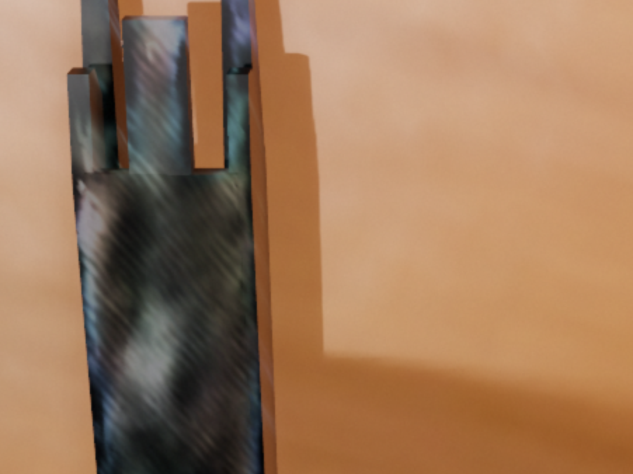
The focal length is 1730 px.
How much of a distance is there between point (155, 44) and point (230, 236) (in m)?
0.015

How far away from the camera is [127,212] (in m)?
0.126

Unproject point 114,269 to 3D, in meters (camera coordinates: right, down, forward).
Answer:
(-0.015, 0.002, 0.128)

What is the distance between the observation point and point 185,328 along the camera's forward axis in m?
0.129

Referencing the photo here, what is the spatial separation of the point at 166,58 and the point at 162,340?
2.1 centimetres

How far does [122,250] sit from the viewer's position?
128 mm

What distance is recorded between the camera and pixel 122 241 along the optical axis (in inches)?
5.01

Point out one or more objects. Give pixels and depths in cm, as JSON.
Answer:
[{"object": "small dark clip", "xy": [157, 251], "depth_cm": 12.7}]

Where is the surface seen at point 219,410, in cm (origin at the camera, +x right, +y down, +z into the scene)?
(-0.7, 1.3, 13.1)

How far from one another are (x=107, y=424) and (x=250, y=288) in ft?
0.052

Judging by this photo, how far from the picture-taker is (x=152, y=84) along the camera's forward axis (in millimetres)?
124

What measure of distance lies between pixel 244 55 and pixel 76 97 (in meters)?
0.013

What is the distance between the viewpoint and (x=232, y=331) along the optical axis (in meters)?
0.129

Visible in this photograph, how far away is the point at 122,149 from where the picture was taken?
5.19 inches

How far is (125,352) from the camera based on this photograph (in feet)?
0.427
